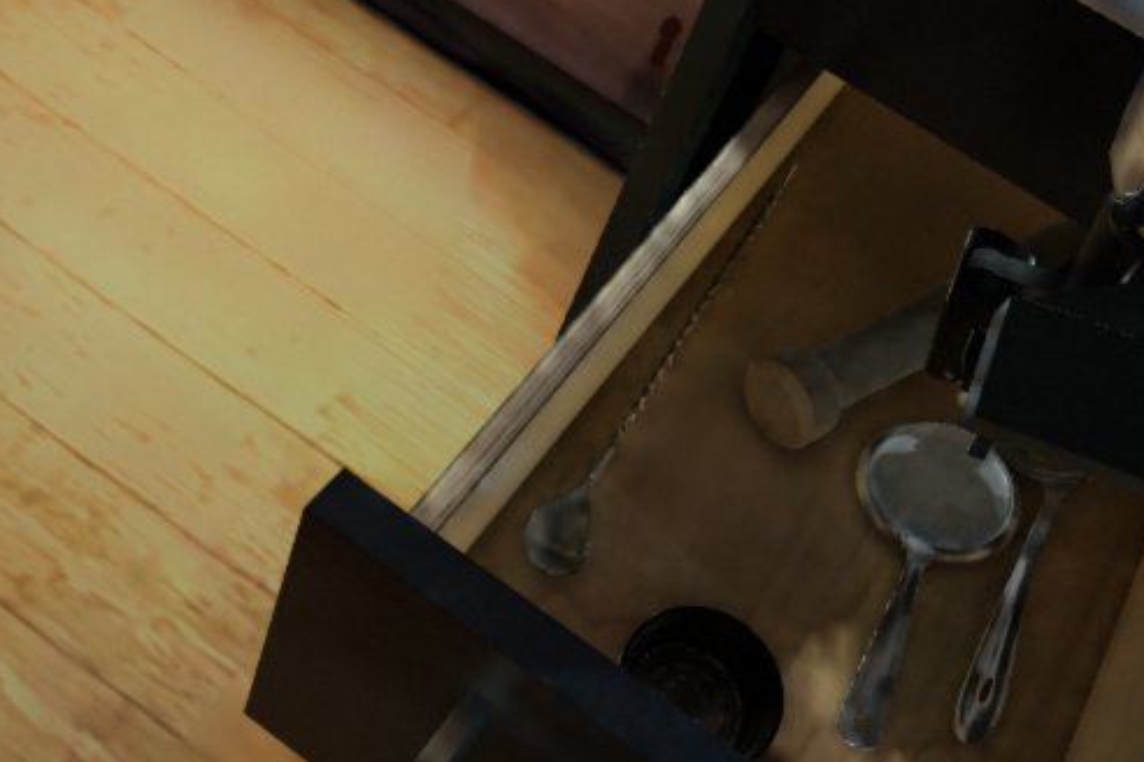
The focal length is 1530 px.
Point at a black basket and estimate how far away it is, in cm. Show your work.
Position in the image: (712, 633)
Endpoints: (648, 620), (782, 717)
Apparent size = √((782 − 648)² + (717 − 620)²) = 165 px
Real size ≈ 6.0 cm
Distance = focal length × real size ÷ apparent size = 1530 × 6.0 ÷ 165 = 55.6 cm
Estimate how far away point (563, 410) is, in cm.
61.2
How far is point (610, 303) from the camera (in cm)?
59.1
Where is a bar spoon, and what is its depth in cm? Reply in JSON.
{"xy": [549, 528], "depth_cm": 61.7}
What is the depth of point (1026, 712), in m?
0.624
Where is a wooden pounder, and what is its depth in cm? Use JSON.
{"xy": [863, 361], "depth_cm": 67.7}
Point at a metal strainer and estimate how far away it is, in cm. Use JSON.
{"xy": [949, 514], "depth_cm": 64.7}
